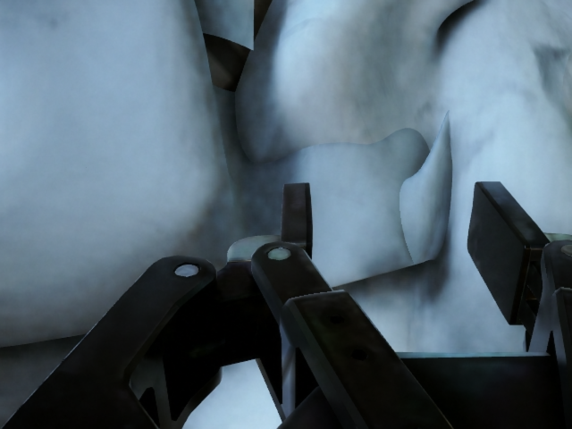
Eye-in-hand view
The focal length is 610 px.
(1) From the camera, how far is point x=241, y=184?
Solution: Estimated at 8.2 in.
(2) Which is further off, point x=184, y=337 or point x=165, y=64?
Solution: Point x=165, y=64 sits farther back.
(3) Depth of point x=424, y=246 from the viewer?
Solution: It's 8.2 in away.
